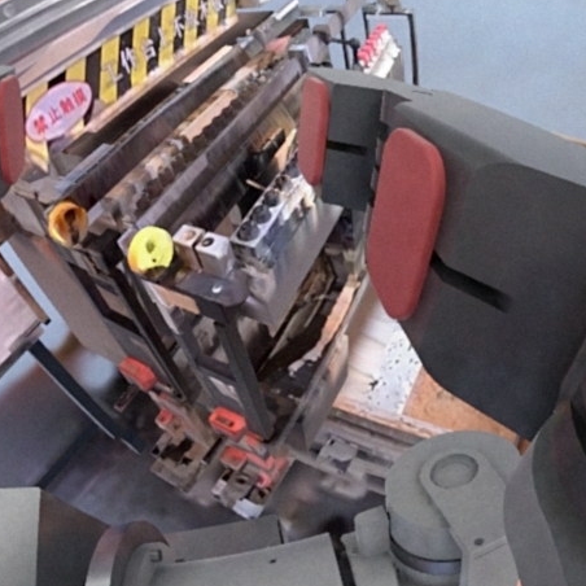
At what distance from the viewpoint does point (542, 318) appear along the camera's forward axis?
0.210 ft

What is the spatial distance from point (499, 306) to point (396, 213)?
0.03 metres

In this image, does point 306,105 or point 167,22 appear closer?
point 306,105

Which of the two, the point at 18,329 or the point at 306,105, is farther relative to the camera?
the point at 18,329

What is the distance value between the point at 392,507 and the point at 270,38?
800mm

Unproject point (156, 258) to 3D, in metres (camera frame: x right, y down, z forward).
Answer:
(-0.135, -0.033, 0.443)

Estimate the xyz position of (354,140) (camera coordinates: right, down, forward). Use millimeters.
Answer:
(19, -44, 131)

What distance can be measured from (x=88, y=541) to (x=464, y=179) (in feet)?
1.13

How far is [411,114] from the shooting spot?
8.5 centimetres

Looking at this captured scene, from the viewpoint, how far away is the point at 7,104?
0.11m

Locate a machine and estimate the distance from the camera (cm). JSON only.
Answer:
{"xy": [99, 166], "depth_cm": 50.9}

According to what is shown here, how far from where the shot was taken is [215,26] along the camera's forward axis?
0.65 m

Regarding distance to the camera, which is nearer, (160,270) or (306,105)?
(306,105)

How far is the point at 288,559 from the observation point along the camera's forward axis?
0.27m

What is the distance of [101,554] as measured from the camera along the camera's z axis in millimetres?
243

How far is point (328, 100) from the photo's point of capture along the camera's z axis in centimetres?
13.0

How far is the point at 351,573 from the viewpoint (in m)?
0.26
